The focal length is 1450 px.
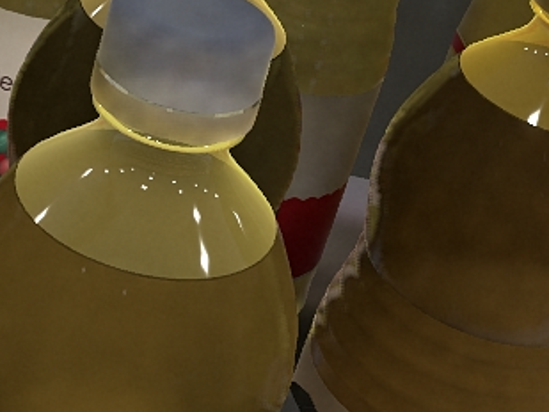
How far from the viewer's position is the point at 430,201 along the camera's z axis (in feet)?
1.217

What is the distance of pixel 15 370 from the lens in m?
0.266

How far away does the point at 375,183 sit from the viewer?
39.1 centimetres

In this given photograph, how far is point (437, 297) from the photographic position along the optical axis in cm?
38.0

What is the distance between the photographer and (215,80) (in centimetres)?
25.6

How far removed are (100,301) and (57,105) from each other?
0.096 meters

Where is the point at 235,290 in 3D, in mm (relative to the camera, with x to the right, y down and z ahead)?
(-7, 16, 272)

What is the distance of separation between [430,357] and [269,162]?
0.073 meters

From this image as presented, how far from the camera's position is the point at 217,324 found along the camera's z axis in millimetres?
269

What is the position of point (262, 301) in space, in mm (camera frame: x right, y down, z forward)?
(-2, 18, 278)

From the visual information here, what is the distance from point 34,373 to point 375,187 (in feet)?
0.490

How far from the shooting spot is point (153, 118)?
0.847 ft

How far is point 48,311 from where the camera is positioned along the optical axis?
10.38 inches

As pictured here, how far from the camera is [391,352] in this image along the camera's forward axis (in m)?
0.393

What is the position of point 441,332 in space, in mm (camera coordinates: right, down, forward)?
(43, 33, 385)
